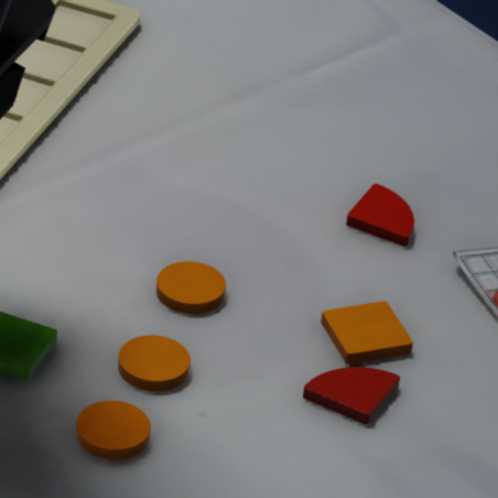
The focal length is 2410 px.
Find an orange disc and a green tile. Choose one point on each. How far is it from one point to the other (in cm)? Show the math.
Orange disc: at (147, 352), depth ≈ 85.8 cm
Green tile: at (9, 352), depth ≈ 85.6 cm
Gap across the image ≈ 4.9 cm
Depth gap = 85.8 − 85.6 = 0.2 cm
Distance = √(gap across the image² + depth gap²) = √(4.9² + 0.2²) = 4.9 cm
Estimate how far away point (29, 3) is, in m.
0.807
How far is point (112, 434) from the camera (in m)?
0.823
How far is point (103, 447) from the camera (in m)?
0.818
